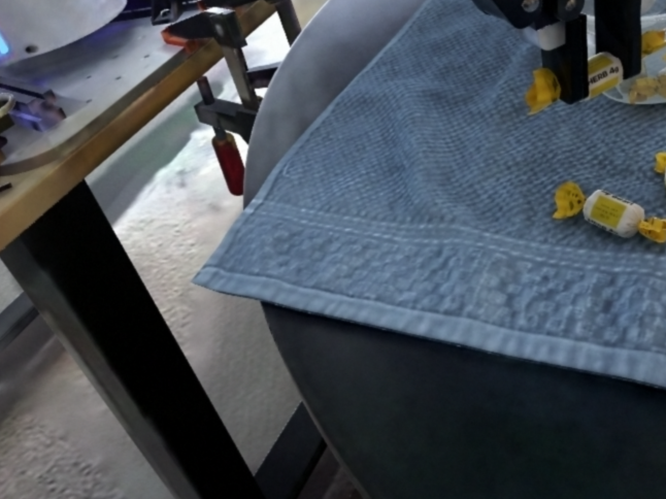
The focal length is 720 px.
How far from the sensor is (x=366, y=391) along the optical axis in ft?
0.954

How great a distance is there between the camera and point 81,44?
0.747m

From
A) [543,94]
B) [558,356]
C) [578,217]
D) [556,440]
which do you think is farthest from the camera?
[578,217]

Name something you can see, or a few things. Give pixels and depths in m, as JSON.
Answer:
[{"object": "wrapped candy", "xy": [619, 211], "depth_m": 0.304}]

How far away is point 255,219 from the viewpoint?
1.304 feet

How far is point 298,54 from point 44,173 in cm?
21.6

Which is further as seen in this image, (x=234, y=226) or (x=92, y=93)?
(x=92, y=93)

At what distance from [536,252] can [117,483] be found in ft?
3.637

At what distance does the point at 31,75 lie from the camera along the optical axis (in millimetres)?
712

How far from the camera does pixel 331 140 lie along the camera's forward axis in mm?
442

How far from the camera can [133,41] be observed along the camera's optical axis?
0.715 metres

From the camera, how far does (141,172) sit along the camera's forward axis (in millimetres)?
2074

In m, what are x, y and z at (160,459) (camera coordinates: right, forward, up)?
(-0.204, 0.865, -0.249)

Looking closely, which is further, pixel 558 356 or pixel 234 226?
pixel 234 226

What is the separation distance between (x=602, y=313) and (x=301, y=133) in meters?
0.245

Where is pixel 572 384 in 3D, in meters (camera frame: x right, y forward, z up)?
(0.090, 0.267, -0.050)

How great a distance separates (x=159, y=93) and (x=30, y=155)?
13.1 centimetres

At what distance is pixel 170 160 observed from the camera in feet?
6.844
